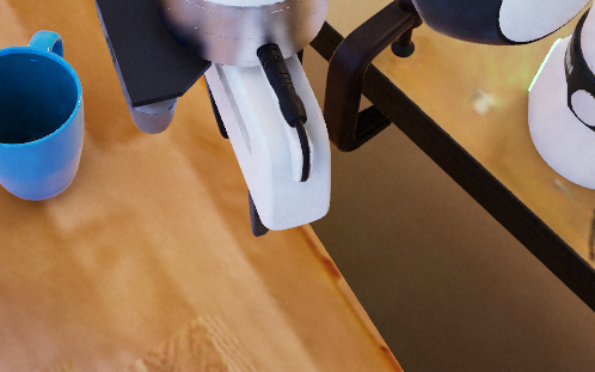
Operator: Depth-wise, the surface at x=300, y=202 or the surface at x=553, y=157: which comes first?
Robot: The surface at x=300, y=202.
Operator: Depth-wise, the surface at x=250, y=331 or the surface at x=480, y=357: which comes first?
Robot: The surface at x=250, y=331.
Operator: Depth-wise, the surface at x=421, y=80 or the surface at x=355, y=213: which comes first?
Robot: The surface at x=421, y=80.
Operator: Can you tell how far the surface at x=550, y=146 is from the camera?
Robot: 100.7 cm.
